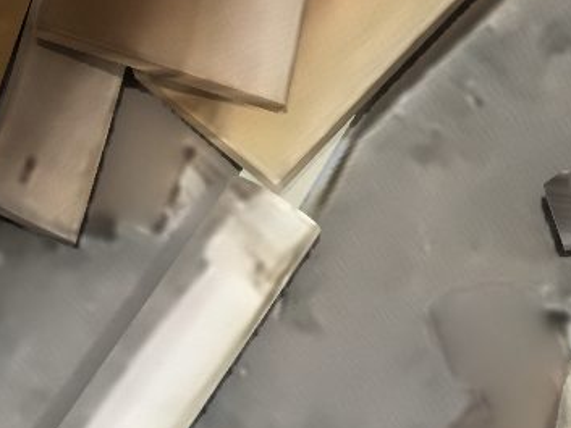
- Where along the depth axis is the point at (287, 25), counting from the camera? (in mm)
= 576
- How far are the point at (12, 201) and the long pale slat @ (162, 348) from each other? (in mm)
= 61
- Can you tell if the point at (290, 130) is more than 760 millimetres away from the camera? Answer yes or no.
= No
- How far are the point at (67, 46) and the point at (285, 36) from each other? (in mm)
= 65
